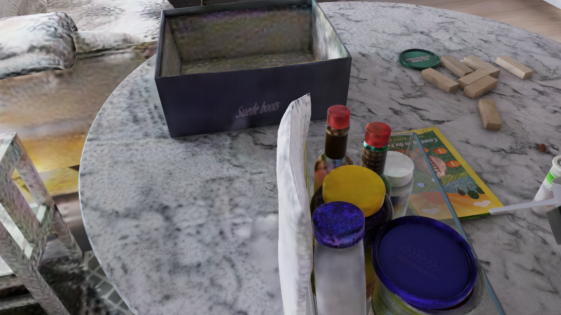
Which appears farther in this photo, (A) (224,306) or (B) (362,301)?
(A) (224,306)

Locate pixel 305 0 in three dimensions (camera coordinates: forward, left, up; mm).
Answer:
(833, -52, 327)

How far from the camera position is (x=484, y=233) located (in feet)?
1.682

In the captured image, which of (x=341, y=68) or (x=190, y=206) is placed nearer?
(x=190, y=206)

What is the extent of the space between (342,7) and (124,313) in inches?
43.46

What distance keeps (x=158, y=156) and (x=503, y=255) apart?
0.514 meters

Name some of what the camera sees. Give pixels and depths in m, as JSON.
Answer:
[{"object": "white packet", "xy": [292, 167], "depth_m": 0.278}, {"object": "container lid", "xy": [429, 265], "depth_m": 0.331}, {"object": "dark blue open box", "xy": [271, 44], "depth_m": 0.883}]

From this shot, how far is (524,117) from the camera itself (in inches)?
27.36

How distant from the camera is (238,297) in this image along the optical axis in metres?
0.461

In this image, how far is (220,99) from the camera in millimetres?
646

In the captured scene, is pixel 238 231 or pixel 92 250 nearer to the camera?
pixel 238 231

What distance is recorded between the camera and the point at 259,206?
56.2 centimetres

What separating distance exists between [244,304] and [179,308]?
0.240 ft

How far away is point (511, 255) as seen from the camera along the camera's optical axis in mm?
486

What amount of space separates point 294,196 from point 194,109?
0.426m

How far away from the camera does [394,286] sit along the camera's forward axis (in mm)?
311

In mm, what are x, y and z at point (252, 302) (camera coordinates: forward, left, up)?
(455, 31, -164)

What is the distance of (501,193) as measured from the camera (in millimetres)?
563
